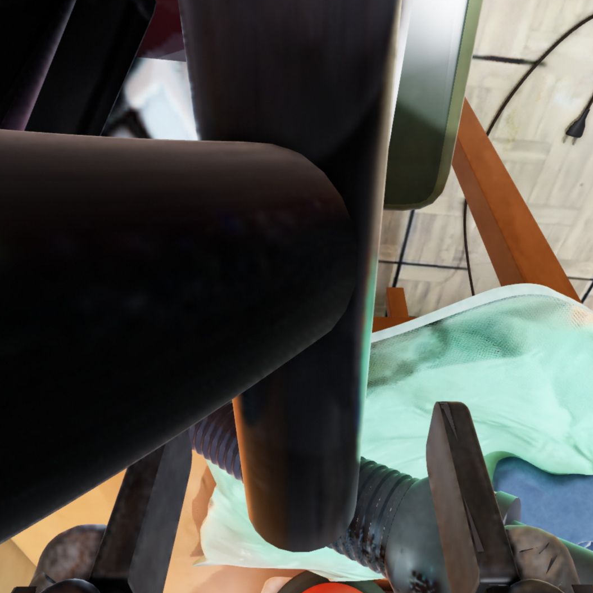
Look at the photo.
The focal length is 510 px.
Q1. What's the depth to the spot at pixel column 348, row 225? Give it in millimeters. Digits only.
A1. 67

Q2. What's the depth to the black power cord at column 580, row 124? Give it in millimeters. Digits only.
A2. 869

Q3. What's the depth to the spot at pixel column 100, row 531? Give it in millimeters. Digits only.
A3. 91

Q4. What's the depth to the spot at pixel column 326, row 345? Give it in millimeters. Digits only.
A4. 92

Q5. What's the depth to the spot at pixel column 507, row 243? Give it in millimeters. Digits only.
A5. 457

Q6. What's the depth to the spot at pixel column 356, row 127? Give it in millimeters. Digits only.
A6. 71

Q7. Distance from camera: which is greater, the spot at pixel column 99, row 111 or the spot at pixel column 445, row 476?
A7. spot at pixel column 99, row 111

Q8. Estimate how far the spot at pixel column 326, row 345 lies from the black power cord at column 580, row 124 in the physical scene. Give it in millimeters. Digits only.
A8. 973

